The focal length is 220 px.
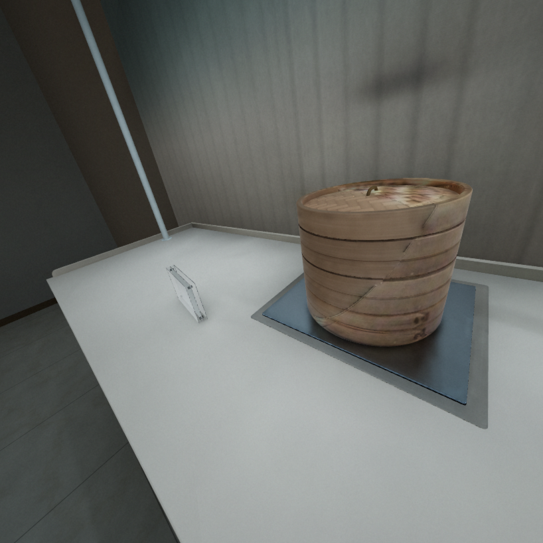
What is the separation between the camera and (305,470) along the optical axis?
27.3 centimetres

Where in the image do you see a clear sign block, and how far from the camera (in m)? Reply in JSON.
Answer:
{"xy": [191, 303], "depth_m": 0.513}

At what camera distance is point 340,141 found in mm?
621

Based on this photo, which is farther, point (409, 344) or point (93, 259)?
point (93, 259)

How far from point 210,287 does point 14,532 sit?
4.686 feet

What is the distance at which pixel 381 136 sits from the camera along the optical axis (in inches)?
21.68

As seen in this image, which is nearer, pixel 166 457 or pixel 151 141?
pixel 166 457

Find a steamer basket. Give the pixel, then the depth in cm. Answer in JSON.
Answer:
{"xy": [386, 259], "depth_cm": 30.6}

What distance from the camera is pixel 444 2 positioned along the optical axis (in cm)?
38.3

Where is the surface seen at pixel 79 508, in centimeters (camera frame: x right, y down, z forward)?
(-83.6, 102.6, 107.1)

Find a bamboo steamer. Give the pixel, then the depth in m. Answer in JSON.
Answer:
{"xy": [331, 207], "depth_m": 0.363}

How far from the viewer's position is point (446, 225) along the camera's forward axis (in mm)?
284

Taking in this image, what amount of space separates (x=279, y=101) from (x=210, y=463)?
890 mm

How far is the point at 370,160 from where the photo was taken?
23.40 inches

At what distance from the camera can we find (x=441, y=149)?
48.7cm

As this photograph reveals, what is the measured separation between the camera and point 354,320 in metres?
0.382

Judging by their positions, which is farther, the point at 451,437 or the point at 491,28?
the point at 491,28

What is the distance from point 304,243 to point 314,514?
0.339 m

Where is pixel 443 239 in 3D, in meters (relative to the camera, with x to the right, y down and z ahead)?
(0.236, -0.048, 0.294)

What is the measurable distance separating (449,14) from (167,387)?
0.868 metres
